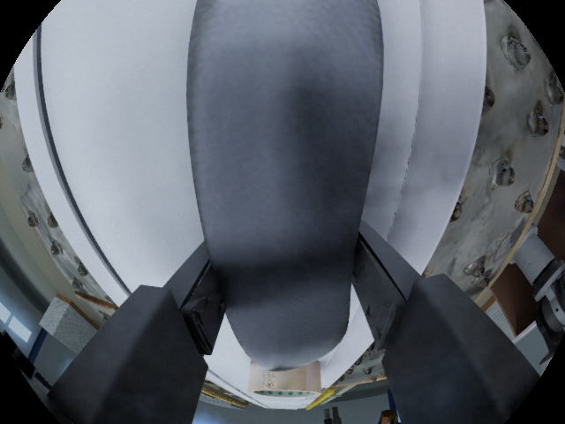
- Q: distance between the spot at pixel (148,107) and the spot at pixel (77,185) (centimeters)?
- ~8.2 cm.
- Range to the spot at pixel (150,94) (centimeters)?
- ~6.4 cm.
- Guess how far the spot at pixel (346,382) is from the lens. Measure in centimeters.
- ~56.4 cm.
